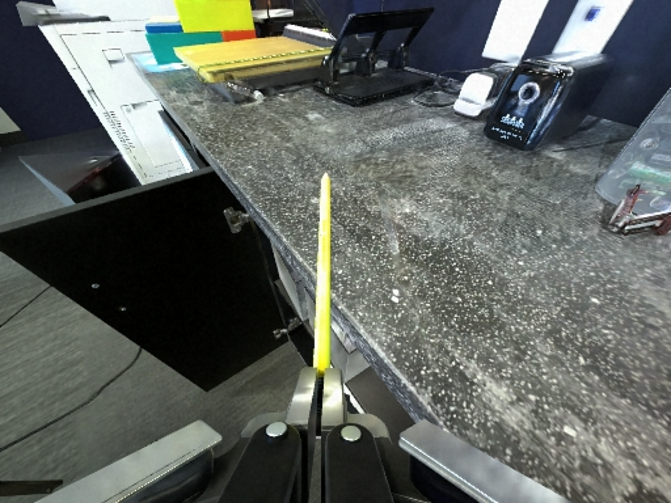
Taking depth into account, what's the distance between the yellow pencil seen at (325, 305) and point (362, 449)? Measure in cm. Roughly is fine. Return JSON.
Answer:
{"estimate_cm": 8}
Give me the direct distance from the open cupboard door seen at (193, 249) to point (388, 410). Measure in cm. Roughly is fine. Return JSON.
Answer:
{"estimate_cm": 48}
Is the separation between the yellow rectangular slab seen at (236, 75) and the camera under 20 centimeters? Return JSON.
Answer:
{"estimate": false}
